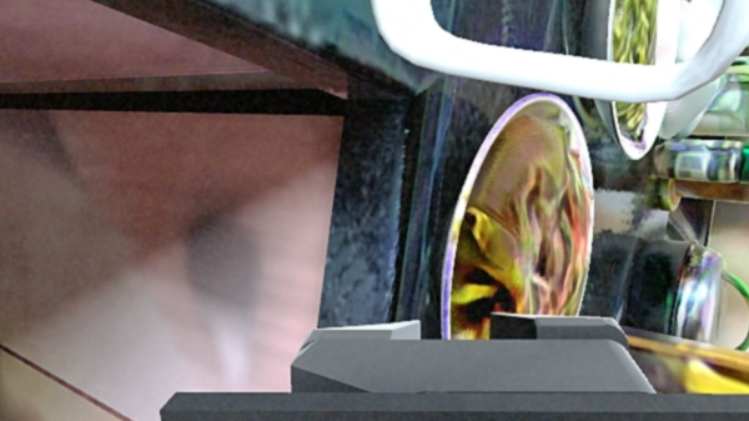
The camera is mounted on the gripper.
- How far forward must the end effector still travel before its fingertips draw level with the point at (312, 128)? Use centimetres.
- 10.0 centimetres
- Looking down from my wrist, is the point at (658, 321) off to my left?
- no
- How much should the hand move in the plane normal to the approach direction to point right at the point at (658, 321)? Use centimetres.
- 21.6 centimetres right and 13.9 centimetres down
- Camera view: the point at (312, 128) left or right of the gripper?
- left
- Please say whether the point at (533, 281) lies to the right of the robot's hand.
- yes
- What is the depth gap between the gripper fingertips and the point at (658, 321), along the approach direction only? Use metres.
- 0.340 metres
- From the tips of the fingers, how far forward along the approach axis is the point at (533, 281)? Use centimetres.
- 7.0 centimetres
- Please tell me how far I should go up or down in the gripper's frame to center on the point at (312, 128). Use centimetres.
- 6.7 centimetres up
